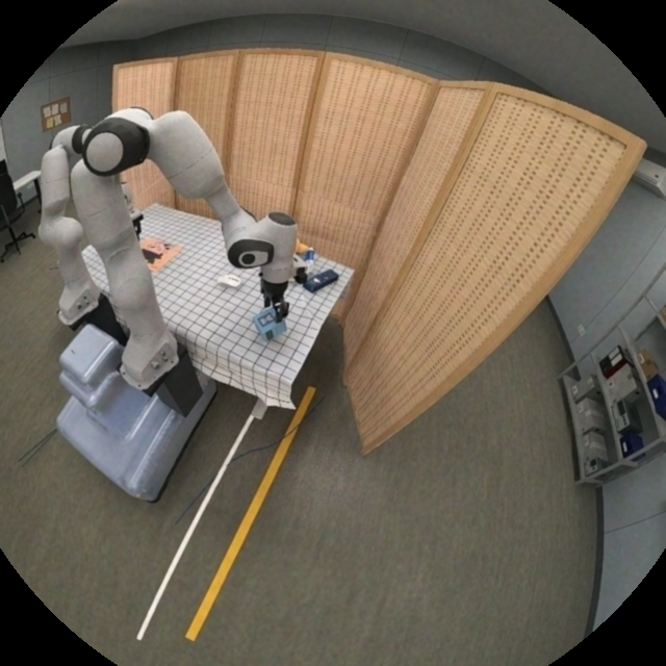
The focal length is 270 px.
Estimate the camera's range to the light blue box @ (267, 332).
849 millimetres
Estimate the camera's range to the dark blue box @ (330, 276).
1170 millimetres
Estimate the camera's range to the surface at (101, 348).
697 millimetres
